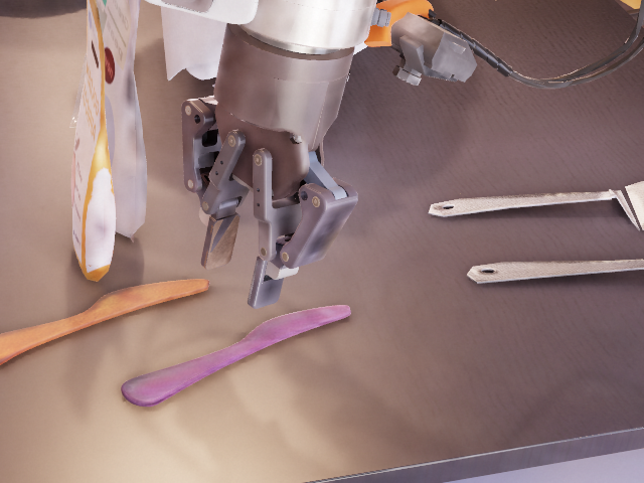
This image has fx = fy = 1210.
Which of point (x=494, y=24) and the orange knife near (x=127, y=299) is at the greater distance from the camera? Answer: point (x=494, y=24)
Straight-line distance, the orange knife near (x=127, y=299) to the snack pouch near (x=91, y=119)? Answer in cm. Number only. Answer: 13.2
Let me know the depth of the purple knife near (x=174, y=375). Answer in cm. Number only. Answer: 78.7
